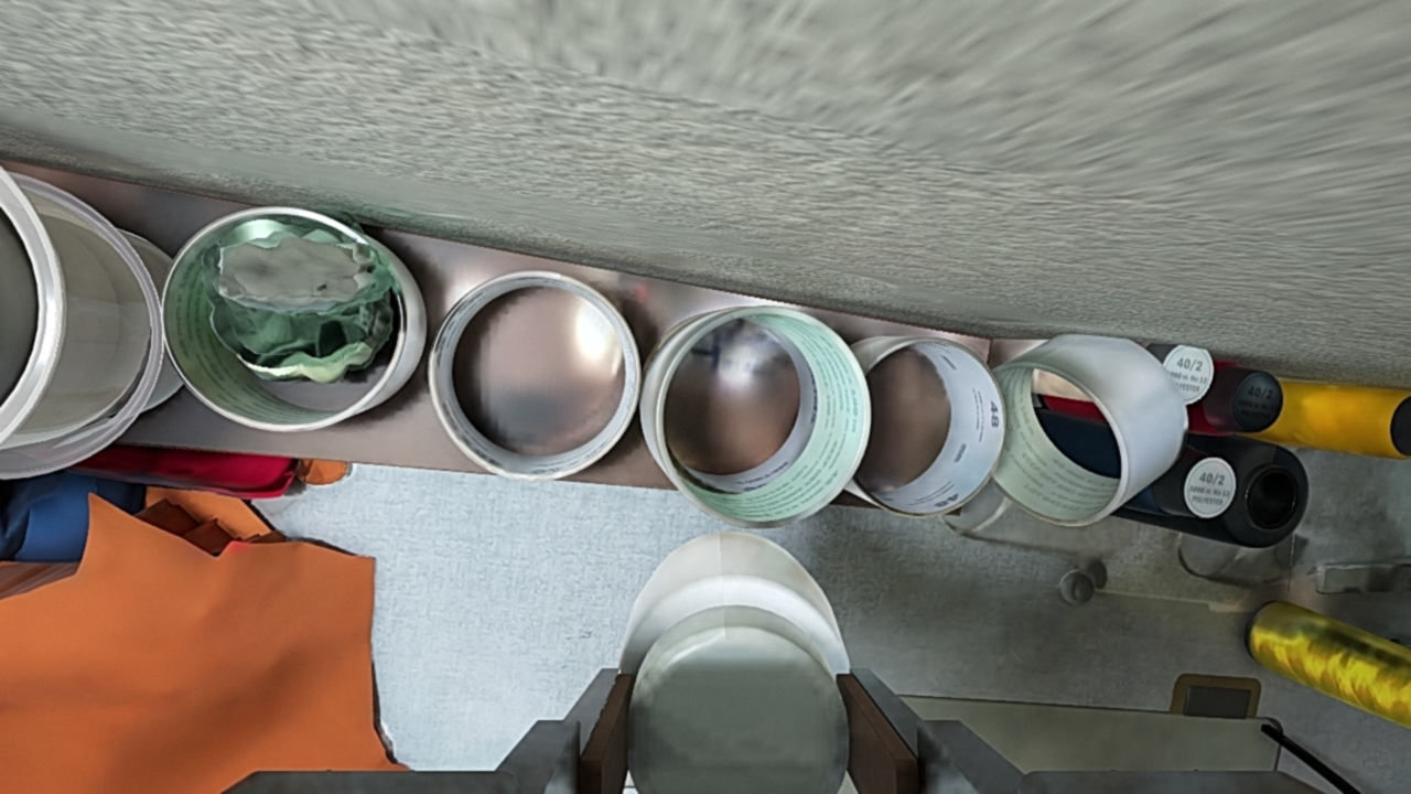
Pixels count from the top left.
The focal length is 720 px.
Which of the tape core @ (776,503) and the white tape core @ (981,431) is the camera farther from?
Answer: The white tape core.
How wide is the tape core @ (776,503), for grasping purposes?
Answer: 80 mm.
